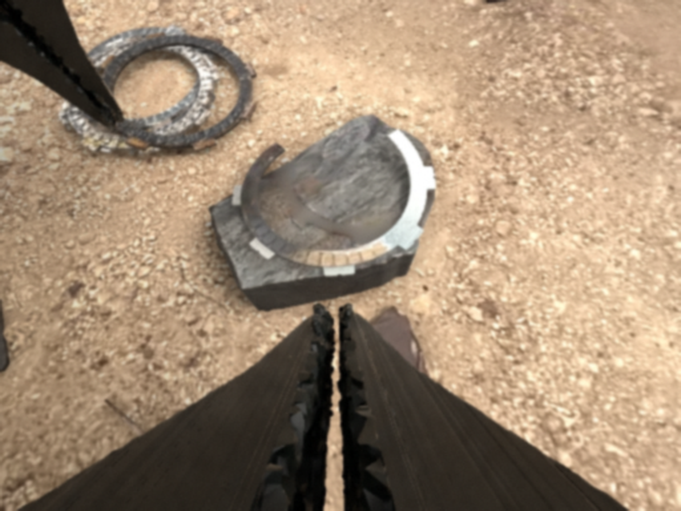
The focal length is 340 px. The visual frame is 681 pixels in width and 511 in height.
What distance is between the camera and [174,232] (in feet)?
0.743

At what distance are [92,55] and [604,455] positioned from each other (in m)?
0.451

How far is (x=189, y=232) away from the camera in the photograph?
22.6cm

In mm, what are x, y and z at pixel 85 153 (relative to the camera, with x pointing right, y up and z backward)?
(-191, 76, -252)

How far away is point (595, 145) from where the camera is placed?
0.242 meters

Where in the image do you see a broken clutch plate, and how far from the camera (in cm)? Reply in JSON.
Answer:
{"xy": [342, 260], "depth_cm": 17.4}

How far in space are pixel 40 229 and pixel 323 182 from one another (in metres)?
0.193

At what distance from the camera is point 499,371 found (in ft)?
0.604

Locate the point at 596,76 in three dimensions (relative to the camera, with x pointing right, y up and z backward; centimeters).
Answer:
(19.8, 13.9, -26.0)

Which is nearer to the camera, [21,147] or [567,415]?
[567,415]

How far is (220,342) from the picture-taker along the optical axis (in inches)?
7.66

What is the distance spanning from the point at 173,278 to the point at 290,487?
21.1 cm

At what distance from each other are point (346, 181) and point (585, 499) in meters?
0.195

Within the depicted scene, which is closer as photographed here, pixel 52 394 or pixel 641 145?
pixel 52 394

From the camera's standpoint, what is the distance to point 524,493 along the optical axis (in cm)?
2.1

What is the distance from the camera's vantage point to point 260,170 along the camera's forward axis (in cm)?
21.1

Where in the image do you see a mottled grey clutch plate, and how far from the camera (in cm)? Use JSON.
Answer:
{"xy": [149, 123], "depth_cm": 25.9}

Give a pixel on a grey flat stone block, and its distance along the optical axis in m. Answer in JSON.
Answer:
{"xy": [311, 196], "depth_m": 0.201}

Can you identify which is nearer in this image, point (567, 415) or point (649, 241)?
point (567, 415)

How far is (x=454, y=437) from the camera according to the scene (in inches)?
1.08
